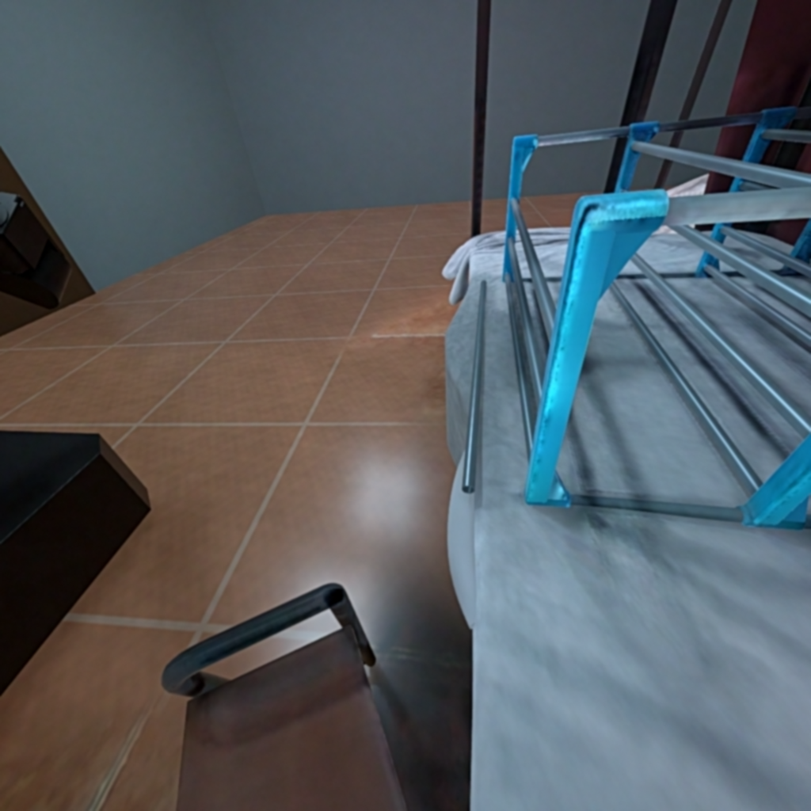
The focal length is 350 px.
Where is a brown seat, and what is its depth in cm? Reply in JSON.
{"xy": [335, 762], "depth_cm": 27.5}
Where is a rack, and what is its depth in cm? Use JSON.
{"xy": [473, 419], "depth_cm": 40.3}
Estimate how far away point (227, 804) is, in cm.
26.3
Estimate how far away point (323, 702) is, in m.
0.30
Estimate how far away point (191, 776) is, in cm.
27.6
